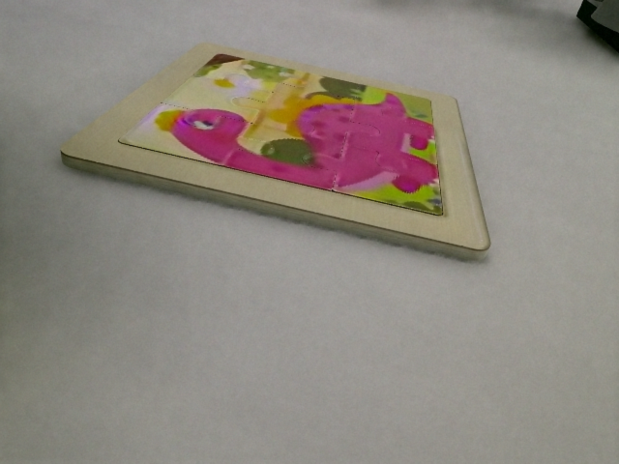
Question: How far is the wooden dinosaur puzzle board at pixel (x=452, y=231) from where the picture was taken?
Answer: ~12.5 cm.

Question: Kindly provide the distance between the wooden dinosaur puzzle board at pixel (x=452, y=231) and pixel (x=181, y=142).
Answer: ~7.6 cm.

Question: which is nearer, pixel (x=204, y=152) or pixel (x=89, y=321)
Answer: Pixel (x=89, y=321).

